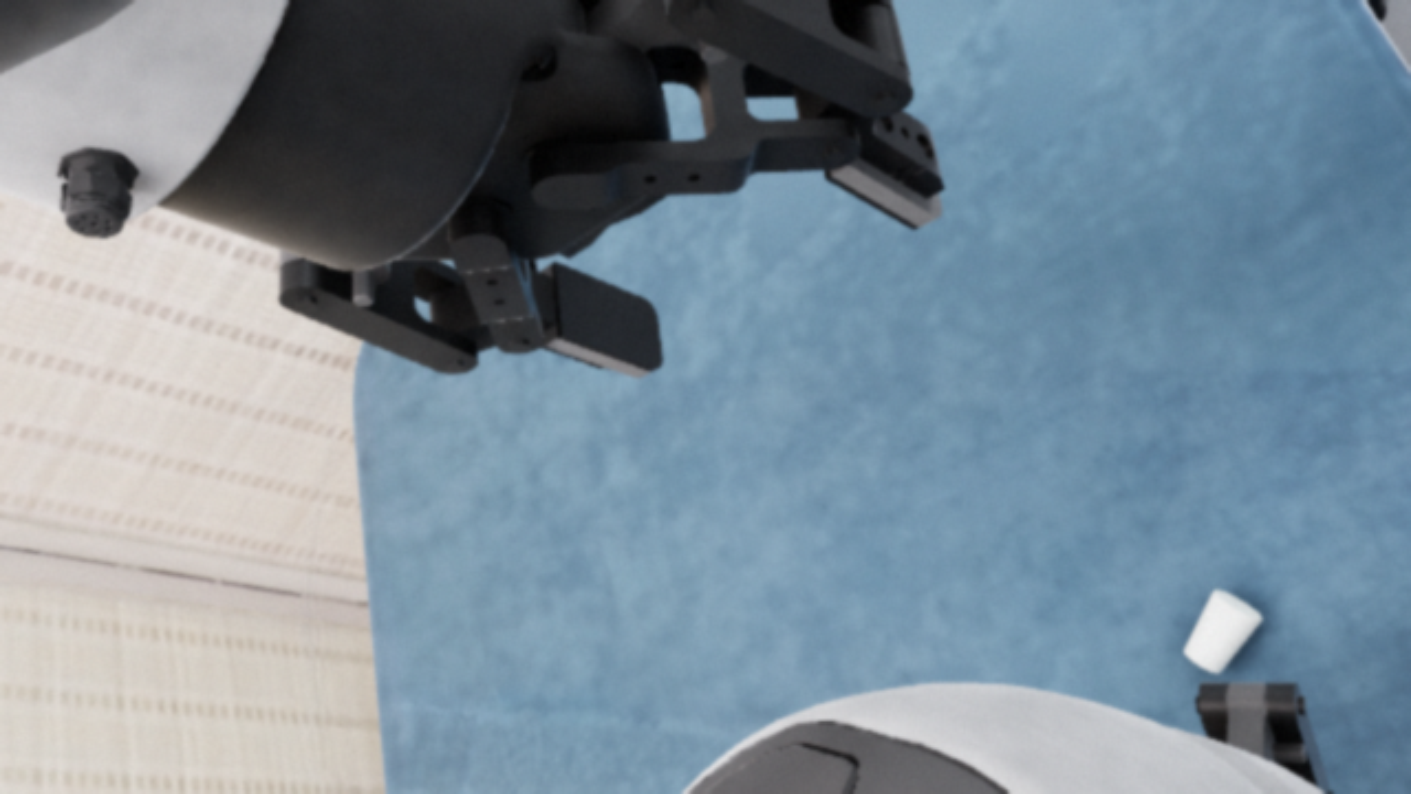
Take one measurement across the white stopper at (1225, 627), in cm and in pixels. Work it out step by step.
Real size ≈ 2.9 cm
Edge pixels: (1205, 668), (1240, 600)
Size in pixels = √((1240 - 1205)² + (668 - 600)²) = 76 px
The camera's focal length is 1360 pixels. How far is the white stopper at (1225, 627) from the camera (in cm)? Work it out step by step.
Depth = focal length · real size / size in pixels = 1360 · 2.9 / 76 = 51.9 cm
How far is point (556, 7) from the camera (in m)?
0.251
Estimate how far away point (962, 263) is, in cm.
66.9
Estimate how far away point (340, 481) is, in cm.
115.1
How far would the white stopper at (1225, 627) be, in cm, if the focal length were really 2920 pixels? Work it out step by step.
Depth = focal length · real size / size in pixels = 2920 · 2.9 / 76 = 111.4 cm
